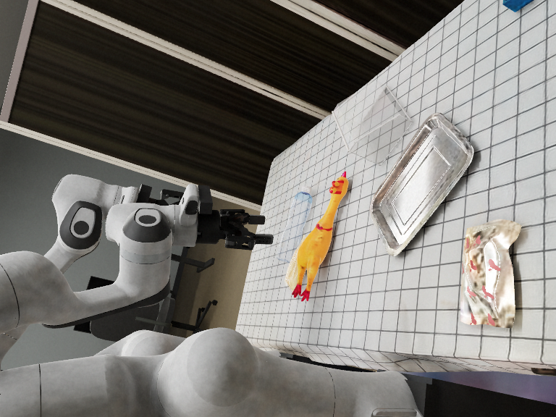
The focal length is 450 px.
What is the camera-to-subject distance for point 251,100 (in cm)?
196.7

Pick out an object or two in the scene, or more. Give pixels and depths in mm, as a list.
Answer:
- shiny snack bag (486, 263): 636 mm
- orange rubber chicken (308, 250): 1102 mm
- metal tray (442, 152): 833 mm
- clear blue plastic bottle (305, 198): 1281 mm

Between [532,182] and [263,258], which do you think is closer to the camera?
[532,182]

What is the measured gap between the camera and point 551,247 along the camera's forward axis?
1.911 ft

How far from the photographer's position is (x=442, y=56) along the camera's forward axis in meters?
0.93

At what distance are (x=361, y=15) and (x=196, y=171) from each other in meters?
0.96

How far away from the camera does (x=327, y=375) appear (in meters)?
0.67

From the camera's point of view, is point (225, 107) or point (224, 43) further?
point (225, 107)

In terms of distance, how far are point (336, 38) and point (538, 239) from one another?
1163 mm

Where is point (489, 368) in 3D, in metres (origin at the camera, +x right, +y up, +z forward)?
(0.323, -0.244, 0.680)

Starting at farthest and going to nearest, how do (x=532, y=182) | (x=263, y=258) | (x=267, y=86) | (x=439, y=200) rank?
(x=267, y=86), (x=263, y=258), (x=439, y=200), (x=532, y=182)

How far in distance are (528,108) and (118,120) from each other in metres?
1.60

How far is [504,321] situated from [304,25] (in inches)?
48.83

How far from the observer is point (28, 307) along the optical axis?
639 mm

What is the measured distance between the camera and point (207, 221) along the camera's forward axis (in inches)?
36.72

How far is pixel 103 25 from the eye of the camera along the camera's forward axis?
5.668 feet

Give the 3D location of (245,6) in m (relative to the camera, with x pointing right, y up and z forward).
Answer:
(-0.111, 0.681, 1.508)

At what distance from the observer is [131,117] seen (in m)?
1.88
